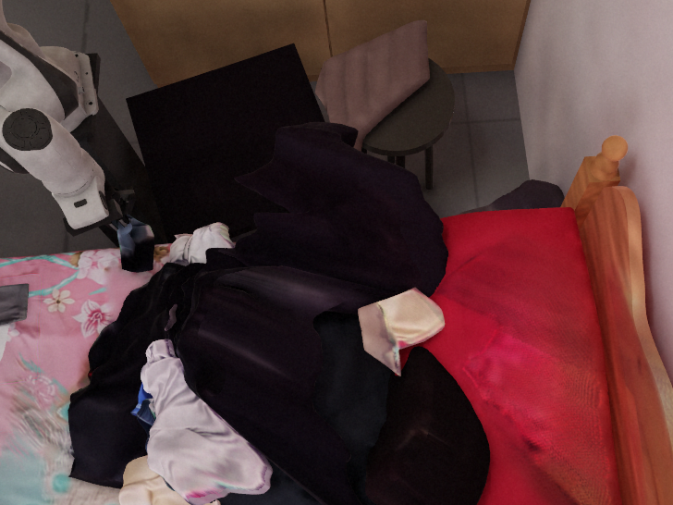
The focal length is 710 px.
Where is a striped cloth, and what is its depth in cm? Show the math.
Position in the image: (350, 94)
Opposite edges: (351, 48), (405, 98)
Size in pixels = sqrt((405 - 351)^2 + (98 - 48)^2) = 74 px
Actual size: about 17.8 cm
Distance from the camera = focal length * actual size / size in pixels = 710 * 17.8 / 74 = 170.8 cm
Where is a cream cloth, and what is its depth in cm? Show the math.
Position in the image: (394, 319)
Opposite edges: (369, 354), (423, 293)
Size in pixels = sqrt((423 - 369)^2 + (354 - 293)^2) = 81 px
Actual size: about 14.8 cm
Distance from the camera = focal length * actual size / size in pixels = 710 * 14.8 / 81 = 129.7 cm
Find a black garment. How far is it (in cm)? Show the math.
Position in the image: (448, 461)
Opposite edges: (381, 427), (489, 458)
Size in pixels = sqrt((489 - 381)^2 + (458 - 427)^2) = 112 px
Actual size: about 18.7 cm
Distance from the camera = focal length * actual size / size in pixels = 710 * 18.7 / 112 = 118.5 cm
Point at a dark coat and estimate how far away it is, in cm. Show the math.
Position in the image: (337, 209)
Opposite edges: (237, 182), (442, 229)
Size in pixels = sqrt((442 - 237)^2 + (229 - 182)^2) = 210 px
Actual size: about 39.5 cm
Distance from the camera = focal length * actual size / size in pixels = 710 * 39.5 / 210 = 133.5 cm
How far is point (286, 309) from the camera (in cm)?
118.5
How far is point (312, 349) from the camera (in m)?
1.151
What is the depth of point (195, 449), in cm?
110.9
